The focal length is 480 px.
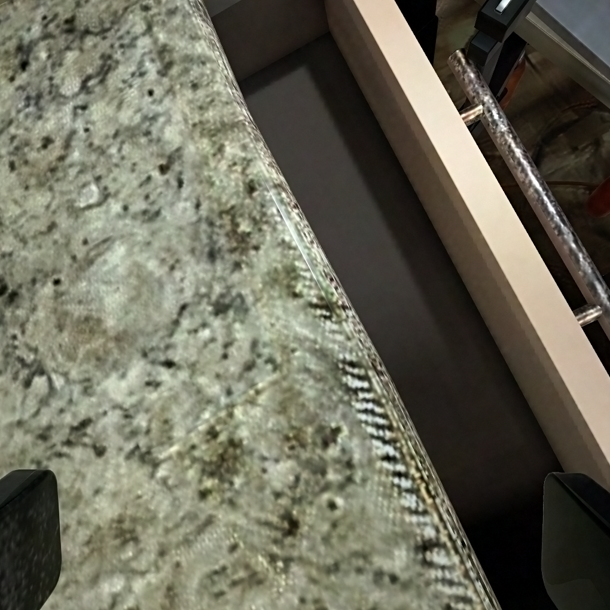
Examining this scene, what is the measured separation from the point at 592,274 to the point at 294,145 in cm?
20.8

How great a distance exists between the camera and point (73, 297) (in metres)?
0.215

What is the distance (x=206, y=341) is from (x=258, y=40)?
233 mm

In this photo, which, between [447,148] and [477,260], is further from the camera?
[477,260]

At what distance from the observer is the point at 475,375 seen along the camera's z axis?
0.304m

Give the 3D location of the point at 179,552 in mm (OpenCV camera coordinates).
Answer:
(-51, 100, 193)

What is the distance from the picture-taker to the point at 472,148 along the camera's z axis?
0.231m

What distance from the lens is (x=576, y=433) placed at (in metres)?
0.229

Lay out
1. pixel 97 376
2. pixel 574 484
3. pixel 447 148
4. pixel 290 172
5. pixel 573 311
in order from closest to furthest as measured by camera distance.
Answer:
pixel 574 484
pixel 97 376
pixel 447 148
pixel 573 311
pixel 290 172

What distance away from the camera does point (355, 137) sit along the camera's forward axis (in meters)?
0.336

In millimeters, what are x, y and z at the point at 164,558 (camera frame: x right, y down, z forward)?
(-57, 102, 194)

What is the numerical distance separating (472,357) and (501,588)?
0.452 ft

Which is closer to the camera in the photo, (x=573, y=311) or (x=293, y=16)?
(x=573, y=311)

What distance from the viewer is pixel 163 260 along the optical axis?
0.209 m

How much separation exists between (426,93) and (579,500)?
8.39 inches

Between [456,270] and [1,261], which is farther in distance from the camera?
[456,270]

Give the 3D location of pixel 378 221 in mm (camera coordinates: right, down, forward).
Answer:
(50, -57, 327)

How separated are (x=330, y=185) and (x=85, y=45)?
0.549ft

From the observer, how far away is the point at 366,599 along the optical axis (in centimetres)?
17.8

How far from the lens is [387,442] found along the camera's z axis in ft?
0.602

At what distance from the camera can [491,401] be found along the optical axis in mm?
301

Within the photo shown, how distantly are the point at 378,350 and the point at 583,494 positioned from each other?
9.54 inches

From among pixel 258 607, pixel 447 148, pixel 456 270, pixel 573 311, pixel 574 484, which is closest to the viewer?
pixel 574 484
